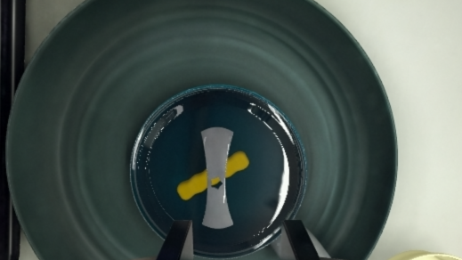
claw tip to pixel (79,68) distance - 17.0 cm.
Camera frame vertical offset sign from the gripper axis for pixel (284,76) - Up.
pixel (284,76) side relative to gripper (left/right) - Right.
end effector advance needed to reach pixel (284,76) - 12.6 cm.
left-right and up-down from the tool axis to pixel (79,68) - 10.2 cm to the left, 7.1 cm up.
